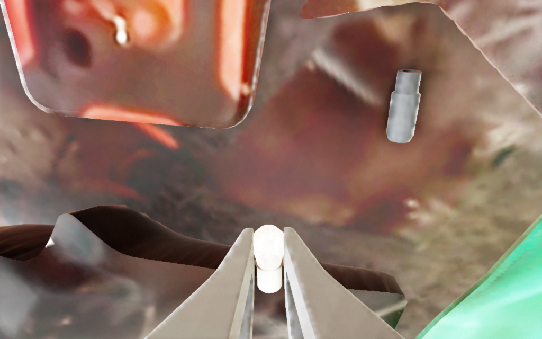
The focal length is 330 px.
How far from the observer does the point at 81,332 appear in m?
0.13

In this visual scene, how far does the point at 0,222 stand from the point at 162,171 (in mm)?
123

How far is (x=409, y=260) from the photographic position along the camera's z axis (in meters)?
0.20

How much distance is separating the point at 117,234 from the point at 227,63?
0.250ft

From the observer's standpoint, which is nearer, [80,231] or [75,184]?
[80,231]

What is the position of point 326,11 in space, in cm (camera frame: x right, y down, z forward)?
(1.7, -4.7, 9.9)

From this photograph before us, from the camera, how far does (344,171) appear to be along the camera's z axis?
0.18 metres

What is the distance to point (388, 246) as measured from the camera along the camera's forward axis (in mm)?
194

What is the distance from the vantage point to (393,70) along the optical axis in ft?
0.50

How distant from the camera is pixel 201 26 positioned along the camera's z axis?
0.11m

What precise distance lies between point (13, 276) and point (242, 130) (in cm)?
11.2

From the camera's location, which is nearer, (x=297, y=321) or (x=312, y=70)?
(x=297, y=321)

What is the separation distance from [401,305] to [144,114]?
0.13m

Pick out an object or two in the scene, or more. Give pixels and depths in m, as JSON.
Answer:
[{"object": "small grey stepped cylinder", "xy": [408, 86], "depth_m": 0.145}, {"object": "small whitish bulb", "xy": [270, 248], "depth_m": 0.110}]

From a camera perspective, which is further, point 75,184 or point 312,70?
point 75,184

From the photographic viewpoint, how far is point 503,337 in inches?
4.96

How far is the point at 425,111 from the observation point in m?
0.16

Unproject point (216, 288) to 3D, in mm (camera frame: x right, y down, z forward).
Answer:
(-12, 26, 73)
